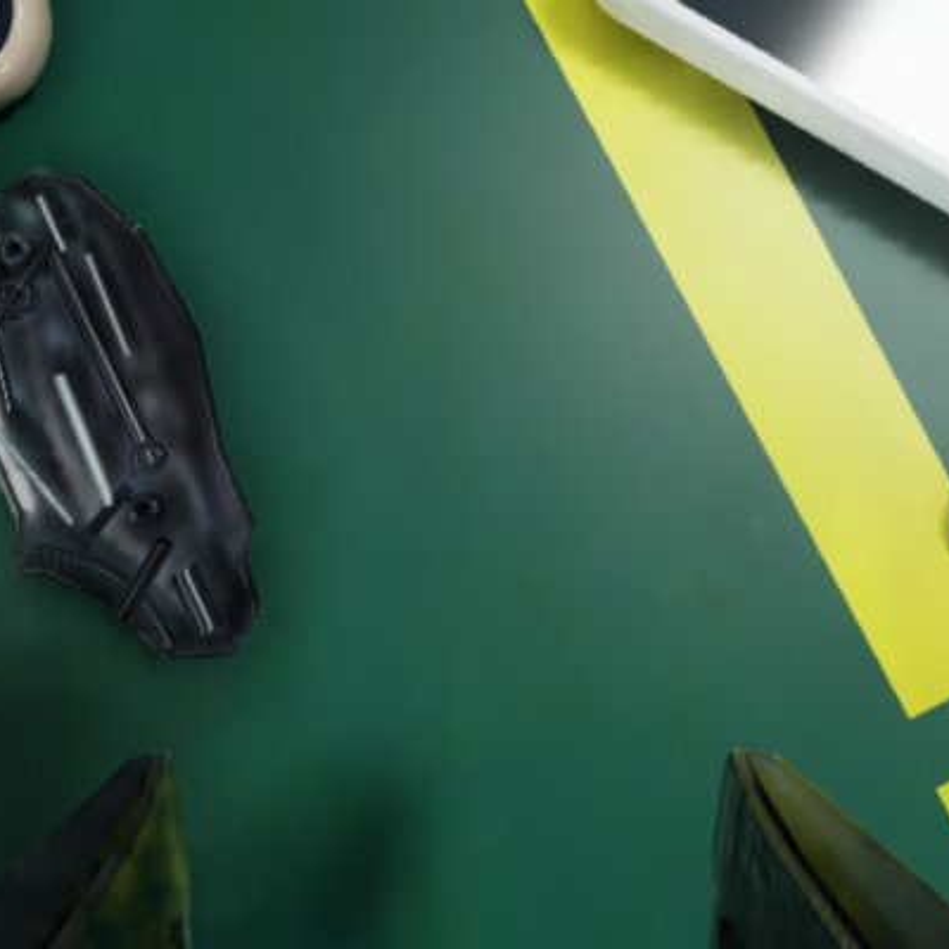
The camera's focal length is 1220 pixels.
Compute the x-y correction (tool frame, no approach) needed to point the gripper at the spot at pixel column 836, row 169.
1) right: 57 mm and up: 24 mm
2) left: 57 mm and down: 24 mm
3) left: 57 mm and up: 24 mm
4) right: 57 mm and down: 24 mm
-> 1)
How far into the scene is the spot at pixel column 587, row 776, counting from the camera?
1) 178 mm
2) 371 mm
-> 1)
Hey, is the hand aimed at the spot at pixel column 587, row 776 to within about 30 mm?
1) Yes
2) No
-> 2)
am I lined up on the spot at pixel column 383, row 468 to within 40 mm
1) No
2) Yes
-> 2)
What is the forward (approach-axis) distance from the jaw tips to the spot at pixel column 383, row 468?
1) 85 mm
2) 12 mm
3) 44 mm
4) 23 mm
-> 1)
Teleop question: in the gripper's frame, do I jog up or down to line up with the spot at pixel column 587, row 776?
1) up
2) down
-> 2)
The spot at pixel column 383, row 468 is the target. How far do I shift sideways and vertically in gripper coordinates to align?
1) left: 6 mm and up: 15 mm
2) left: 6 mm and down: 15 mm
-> 2)
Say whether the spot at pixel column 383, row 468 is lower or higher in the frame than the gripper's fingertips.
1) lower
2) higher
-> 2)
